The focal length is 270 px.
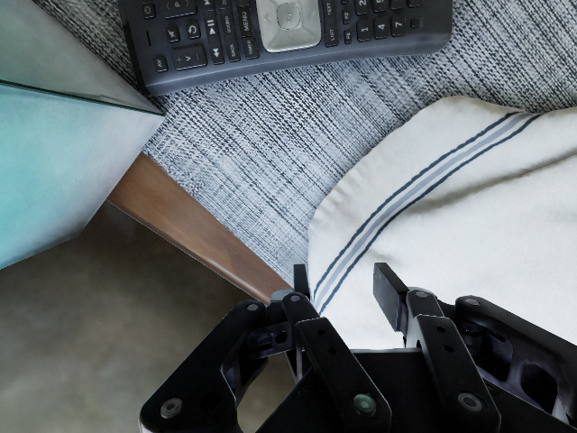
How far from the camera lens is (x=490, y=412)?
0.062 meters

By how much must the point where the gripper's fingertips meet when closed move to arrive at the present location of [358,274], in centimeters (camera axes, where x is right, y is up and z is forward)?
(2.2, -0.7, 3.8)

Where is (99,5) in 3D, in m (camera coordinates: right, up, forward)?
(-0.118, 0.132, 0.170)

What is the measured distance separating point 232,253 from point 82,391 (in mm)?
119

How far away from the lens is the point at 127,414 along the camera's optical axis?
0.167 m

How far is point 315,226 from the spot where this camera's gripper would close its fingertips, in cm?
4.4

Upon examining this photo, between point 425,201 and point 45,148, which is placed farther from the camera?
point 425,201

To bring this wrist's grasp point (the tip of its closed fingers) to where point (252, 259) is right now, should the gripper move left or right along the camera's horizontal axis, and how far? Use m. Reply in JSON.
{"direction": "left", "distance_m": 0.058}

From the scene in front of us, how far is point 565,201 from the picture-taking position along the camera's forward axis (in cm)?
19.4

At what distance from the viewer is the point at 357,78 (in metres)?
0.182

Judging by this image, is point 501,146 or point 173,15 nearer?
point 173,15

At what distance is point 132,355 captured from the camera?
0.656ft

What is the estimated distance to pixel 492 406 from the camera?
0.207ft

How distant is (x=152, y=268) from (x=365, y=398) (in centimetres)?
28.4

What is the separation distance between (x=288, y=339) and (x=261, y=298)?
0.105 meters

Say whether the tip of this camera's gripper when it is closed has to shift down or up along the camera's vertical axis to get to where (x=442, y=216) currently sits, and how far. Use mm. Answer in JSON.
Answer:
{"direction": "up", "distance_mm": 37}

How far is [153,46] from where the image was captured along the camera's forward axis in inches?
6.10

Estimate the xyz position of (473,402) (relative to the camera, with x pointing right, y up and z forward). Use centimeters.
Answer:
(4.4, -4.4, 6.5)

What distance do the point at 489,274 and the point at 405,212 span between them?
83mm

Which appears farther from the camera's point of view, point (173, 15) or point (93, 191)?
point (93, 191)

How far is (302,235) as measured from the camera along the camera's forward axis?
204 mm

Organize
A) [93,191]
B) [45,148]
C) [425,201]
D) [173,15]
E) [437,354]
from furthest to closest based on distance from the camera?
[425,201] → [93,191] → [173,15] → [45,148] → [437,354]

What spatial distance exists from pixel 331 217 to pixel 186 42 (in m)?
0.140

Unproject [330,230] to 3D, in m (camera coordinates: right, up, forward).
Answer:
(0.030, -0.010, 0.198)

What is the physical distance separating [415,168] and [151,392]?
24.0cm

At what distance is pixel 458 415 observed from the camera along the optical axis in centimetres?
6.2

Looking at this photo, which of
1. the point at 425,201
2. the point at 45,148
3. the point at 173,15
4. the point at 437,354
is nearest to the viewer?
the point at 437,354
